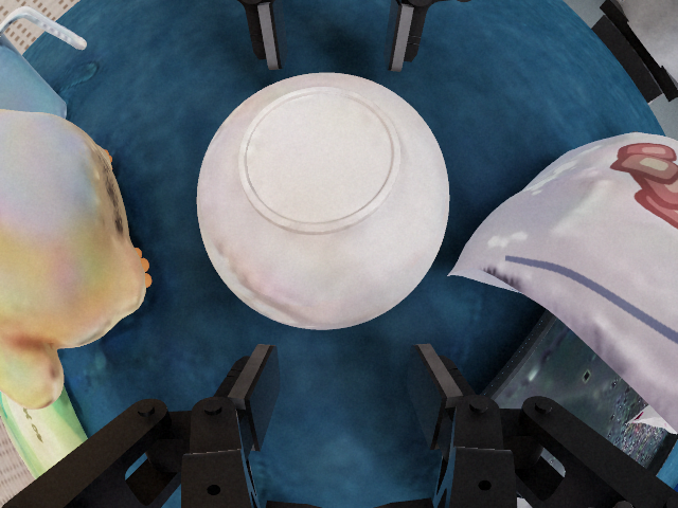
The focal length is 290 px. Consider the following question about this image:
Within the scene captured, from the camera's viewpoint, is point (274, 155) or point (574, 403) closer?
point (274, 155)

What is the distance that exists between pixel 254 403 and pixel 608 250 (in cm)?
11.5

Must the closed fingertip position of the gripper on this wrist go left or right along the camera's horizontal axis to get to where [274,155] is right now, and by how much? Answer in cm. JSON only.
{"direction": "left", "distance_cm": 2.1}

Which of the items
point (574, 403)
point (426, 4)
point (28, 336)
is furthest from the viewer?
point (574, 403)

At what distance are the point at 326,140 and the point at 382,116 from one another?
0.062 feet

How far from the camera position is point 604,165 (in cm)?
8.0

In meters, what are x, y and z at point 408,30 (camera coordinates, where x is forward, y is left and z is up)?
(0.101, -0.031, 0.099)

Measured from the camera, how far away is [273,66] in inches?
4.74

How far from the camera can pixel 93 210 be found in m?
0.088

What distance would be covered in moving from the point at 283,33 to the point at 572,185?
0.148 metres

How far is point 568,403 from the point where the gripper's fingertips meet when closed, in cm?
15.1

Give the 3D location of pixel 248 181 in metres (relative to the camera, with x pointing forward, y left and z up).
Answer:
(0.080, 0.026, 0.021)

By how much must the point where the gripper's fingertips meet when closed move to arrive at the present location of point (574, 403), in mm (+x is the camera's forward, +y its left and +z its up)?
(21, -148, -51)

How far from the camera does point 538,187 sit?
109 mm

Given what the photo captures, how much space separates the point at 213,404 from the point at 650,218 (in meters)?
0.137

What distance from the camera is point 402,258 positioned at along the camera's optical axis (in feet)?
0.292

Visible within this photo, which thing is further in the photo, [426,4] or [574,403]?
[574,403]

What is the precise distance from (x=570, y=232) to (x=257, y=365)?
0.366 feet

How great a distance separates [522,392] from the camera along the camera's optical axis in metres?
0.128

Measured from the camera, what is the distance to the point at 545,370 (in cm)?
13.0

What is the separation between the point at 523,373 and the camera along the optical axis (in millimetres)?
130

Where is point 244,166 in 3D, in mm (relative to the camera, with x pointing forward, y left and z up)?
(80, 28, 26)

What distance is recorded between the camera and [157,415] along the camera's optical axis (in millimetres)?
57

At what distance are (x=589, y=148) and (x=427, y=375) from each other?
0.449ft

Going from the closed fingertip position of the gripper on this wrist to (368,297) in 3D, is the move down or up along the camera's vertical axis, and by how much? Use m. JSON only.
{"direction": "up", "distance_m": 0.031}

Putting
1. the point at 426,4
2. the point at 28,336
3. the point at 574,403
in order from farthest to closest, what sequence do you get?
1. the point at 574,403
2. the point at 426,4
3. the point at 28,336

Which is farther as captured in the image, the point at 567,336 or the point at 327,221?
the point at 567,336
